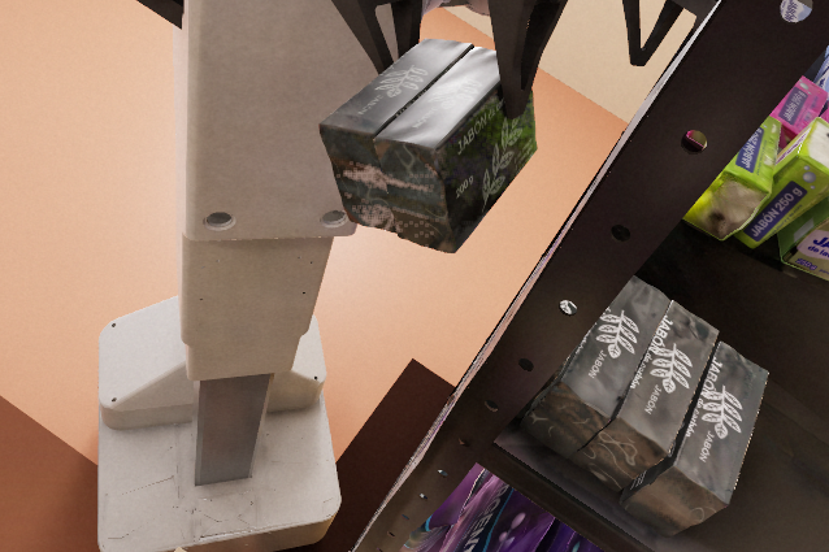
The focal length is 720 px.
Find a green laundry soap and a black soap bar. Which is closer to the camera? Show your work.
Green laundry soap: at (804, 161), depth ≈ 53.6 cm
Black soap bar: at (463, 148), depth ≈ 35.5 cm
Compare the depths: 35.5 < 53.6
Closer: black soap bar
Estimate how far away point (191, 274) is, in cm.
91.4
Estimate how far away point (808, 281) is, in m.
0.597
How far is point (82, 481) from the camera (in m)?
1.749
